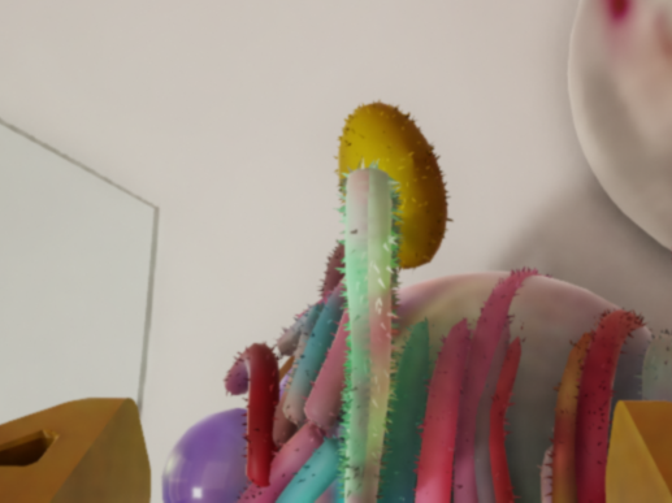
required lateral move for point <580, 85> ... Right
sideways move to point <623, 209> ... Right by 4.6 cm
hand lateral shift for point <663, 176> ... Right by 4.9 cm
